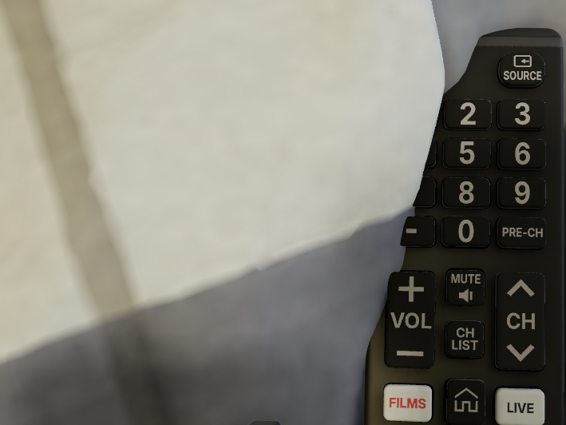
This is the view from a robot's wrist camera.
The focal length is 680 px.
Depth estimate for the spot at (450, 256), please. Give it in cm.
14.3 cm
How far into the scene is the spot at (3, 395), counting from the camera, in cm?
13.6 cm
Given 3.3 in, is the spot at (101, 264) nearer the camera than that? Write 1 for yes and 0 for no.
0
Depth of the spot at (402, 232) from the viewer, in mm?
145 mm
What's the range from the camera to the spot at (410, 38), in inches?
5.4 in
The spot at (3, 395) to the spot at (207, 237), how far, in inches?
1.9 in
